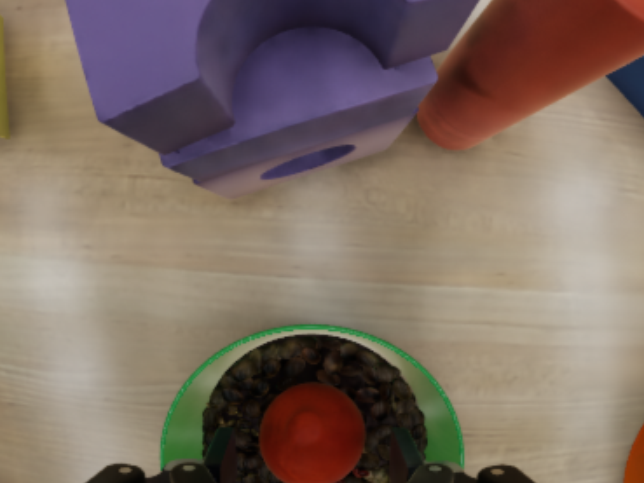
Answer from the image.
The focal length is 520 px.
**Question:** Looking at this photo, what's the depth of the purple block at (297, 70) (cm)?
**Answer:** ~12.0 centimeters

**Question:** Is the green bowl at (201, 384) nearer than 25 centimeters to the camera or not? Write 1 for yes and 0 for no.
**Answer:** 1

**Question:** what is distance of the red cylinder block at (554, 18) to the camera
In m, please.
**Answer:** ~0.099 meters

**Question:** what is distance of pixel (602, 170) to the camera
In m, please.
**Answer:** ~0.234 meters

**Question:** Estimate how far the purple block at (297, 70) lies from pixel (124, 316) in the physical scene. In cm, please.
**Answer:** ~16.2 centimeters

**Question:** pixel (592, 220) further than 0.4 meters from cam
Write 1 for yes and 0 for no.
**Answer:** 0

